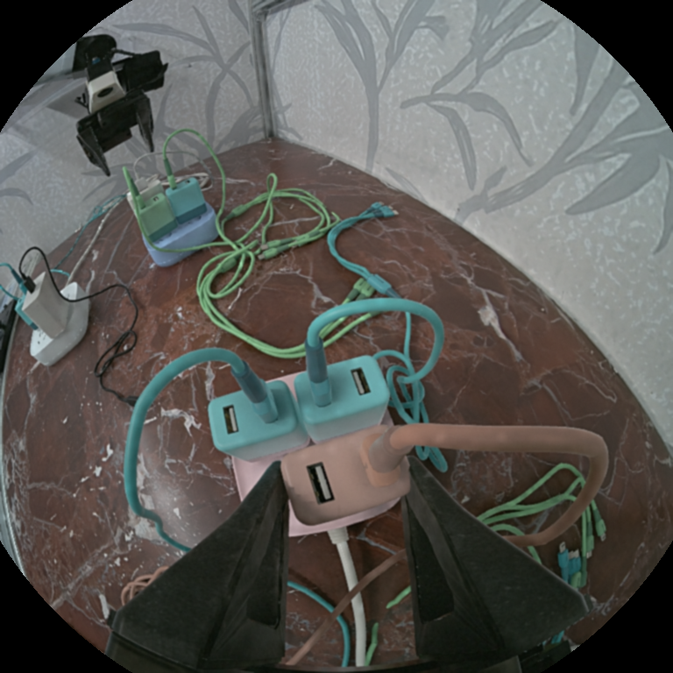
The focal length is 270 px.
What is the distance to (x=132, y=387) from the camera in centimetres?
19.7

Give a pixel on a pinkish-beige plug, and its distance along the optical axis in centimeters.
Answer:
[379,477], 6.2 centimeters

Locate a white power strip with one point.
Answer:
[56,349]

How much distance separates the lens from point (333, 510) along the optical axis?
0.07m

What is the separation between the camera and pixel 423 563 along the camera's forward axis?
64 millimetres

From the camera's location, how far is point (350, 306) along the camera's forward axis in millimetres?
72

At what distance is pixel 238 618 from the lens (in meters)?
0.03

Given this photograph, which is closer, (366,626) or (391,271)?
(366,626)

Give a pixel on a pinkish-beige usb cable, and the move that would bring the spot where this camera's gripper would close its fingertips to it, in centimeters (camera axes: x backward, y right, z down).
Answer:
(547, 442), offset (6.8, 2.3, -3.8)

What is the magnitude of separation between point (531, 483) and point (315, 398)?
18.6 cm

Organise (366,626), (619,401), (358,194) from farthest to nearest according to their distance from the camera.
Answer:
(358,194) > (619,401) > (366,626)

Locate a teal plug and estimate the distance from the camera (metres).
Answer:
(319, 400), 0.103 metres

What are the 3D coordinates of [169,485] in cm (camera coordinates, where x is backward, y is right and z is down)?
(-15.4, -12.5, 11.1)

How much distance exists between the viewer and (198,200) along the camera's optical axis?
0.27 metres

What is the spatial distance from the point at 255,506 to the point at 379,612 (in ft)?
0.49

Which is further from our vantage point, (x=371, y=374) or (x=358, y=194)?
(x=358, y=194)

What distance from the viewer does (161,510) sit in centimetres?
14.3

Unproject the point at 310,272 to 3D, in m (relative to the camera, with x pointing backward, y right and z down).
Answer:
(-0.263, -0.026, -0.063)

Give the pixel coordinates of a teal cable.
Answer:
[156, 389]

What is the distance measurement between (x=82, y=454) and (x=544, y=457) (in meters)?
0.41

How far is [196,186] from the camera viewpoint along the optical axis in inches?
9.91

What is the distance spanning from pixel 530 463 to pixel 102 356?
41.0cm
